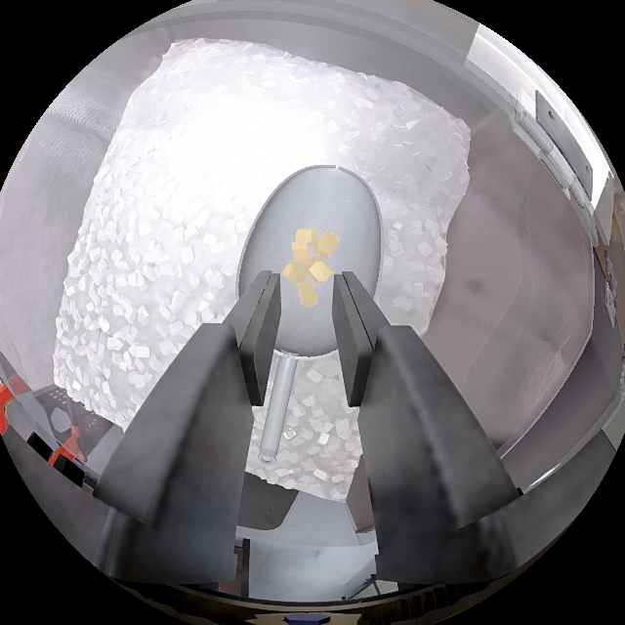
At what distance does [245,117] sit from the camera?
0.13 m

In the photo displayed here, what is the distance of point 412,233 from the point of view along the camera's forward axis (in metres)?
0.16

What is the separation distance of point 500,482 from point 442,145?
216 millimetres

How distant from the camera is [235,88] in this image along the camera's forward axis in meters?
0.12

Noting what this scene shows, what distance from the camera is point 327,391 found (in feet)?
0.57

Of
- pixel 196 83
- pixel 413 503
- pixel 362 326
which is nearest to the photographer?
pixel 413 503

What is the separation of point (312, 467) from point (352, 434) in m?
0.05

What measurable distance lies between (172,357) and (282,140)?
19.3 cm

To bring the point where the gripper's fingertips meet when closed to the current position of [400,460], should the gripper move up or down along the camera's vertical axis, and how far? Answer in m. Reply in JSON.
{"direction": "down", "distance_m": 0.028}

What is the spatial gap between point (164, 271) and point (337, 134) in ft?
0.60

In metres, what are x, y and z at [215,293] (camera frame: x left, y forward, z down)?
(0.071, 0.159, -0.014)

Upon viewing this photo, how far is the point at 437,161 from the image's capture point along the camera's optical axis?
5.55 inches

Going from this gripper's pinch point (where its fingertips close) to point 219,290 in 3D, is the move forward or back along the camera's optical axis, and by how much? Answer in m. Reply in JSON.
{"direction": "forward", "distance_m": 0.073}

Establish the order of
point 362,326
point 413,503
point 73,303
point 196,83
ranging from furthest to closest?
point 73,303 > point 196,83 > point 362,326 > point 413,503

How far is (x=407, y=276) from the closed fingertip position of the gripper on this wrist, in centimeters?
9.5

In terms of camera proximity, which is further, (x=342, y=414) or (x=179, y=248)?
(x=342, y=414)

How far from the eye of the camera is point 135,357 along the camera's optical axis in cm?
15.0

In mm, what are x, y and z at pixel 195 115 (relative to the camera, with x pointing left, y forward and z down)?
(98, 125, -165)

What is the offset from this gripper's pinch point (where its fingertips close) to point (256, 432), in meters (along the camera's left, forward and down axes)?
(0.045, 0.083, 0.108)

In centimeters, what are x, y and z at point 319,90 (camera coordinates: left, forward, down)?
(-0.6, 12.9, -18.5)

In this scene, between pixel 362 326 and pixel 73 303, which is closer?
pixel 362 326

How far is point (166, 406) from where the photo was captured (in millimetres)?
22

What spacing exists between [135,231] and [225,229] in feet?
0.25

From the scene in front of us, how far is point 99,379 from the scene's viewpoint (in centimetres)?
14.0

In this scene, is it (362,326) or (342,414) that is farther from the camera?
(342,414)

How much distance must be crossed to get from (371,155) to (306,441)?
0.866 ft

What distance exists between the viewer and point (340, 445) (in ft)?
0.58
